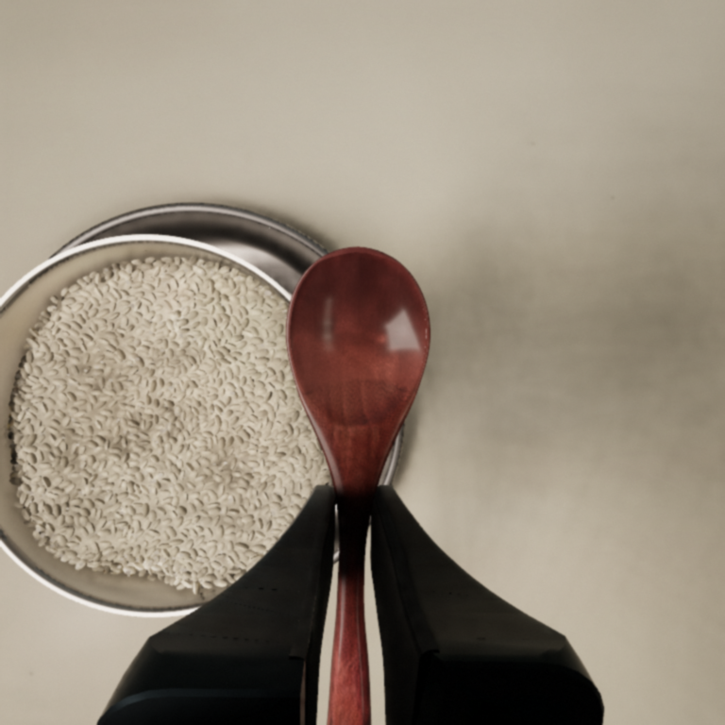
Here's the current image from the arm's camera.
**Question:** Checking: how far is the reddish brown wooden spoon at (340, 337) from my camera right now in inches?
**Answer:** 4.6 inches

**Question:** How much distance separates the camera from the spot at (608, 485) in inches?
**Answer:** 8.5 inches

**Question:** Calculate the distance from the spot at (577, 302) to the reddish brown wooden spoon at (340, 337). Answer in inches.
**Answer:** 6.0 inches

